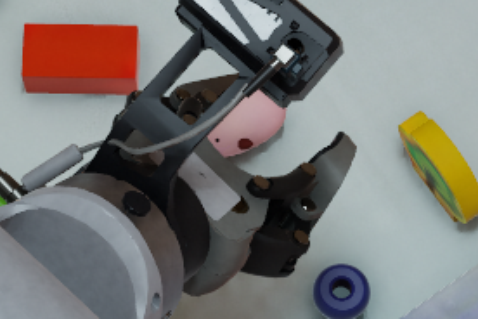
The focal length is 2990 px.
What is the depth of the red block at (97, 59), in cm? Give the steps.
Physical span ≈ 6.1 cm
Edges: (22, 58), (140, 60)
Span in the image = √((140 - 22)² + (60 - 58)²) = 118 px
Distance from the camera = focal length · physical span / span in the image = 2990 · 6.1 / 118 = 154.6 cm
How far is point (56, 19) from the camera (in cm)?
159.0
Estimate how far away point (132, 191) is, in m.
1.242
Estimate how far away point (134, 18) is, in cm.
159.0
